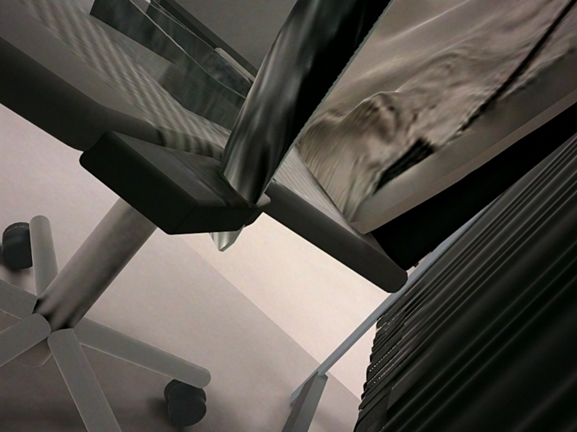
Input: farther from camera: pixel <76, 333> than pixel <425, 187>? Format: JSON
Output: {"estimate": true}
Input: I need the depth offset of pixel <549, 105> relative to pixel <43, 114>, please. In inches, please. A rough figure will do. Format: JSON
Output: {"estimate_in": 6}
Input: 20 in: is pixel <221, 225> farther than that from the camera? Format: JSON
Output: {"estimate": false}
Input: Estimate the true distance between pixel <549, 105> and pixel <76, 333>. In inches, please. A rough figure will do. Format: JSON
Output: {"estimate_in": 20}
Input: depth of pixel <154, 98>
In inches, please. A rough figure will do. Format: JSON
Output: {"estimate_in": 13}
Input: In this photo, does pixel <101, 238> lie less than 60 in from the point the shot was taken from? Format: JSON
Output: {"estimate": true}
